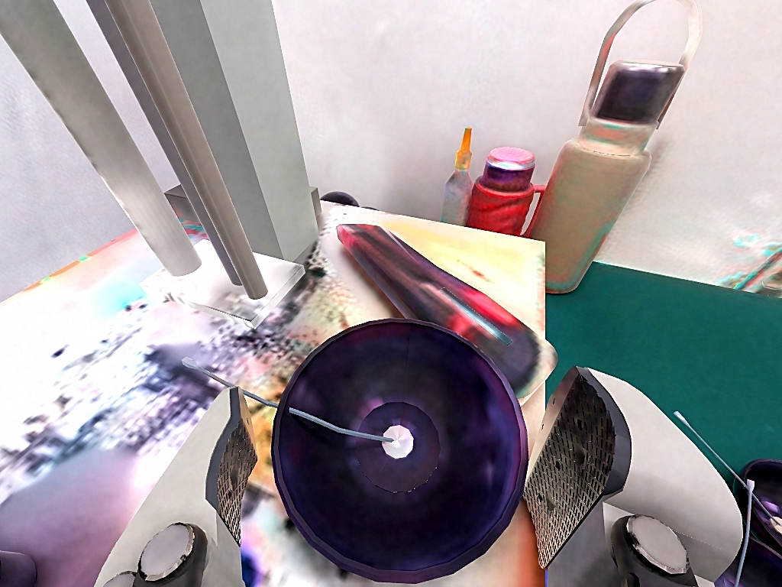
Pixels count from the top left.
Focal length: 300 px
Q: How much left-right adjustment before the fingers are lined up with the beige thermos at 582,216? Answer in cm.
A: right: 20.8
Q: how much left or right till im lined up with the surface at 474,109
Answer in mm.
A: right: 113
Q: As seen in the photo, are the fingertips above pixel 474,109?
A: no
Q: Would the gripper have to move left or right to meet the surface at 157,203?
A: left
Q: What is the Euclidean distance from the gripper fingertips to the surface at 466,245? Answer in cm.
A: 13.5
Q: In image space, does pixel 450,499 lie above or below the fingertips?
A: below
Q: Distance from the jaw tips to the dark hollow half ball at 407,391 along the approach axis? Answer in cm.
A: 1.0
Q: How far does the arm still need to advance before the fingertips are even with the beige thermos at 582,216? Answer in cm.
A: 24.5
